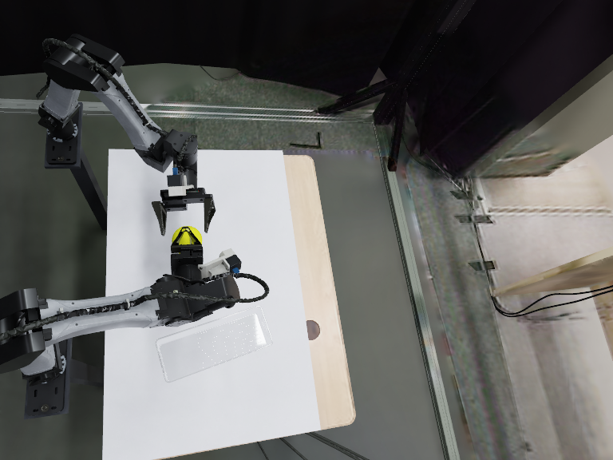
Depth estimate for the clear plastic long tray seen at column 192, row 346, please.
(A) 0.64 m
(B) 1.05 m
B
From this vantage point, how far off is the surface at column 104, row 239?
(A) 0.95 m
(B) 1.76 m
B
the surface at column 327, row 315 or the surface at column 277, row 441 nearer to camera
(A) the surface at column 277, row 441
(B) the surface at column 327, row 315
B
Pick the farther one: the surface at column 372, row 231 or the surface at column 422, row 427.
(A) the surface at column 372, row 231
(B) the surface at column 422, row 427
A
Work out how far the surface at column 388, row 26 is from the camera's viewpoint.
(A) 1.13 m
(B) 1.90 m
B
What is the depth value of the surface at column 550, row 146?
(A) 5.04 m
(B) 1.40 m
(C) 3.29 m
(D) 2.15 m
D
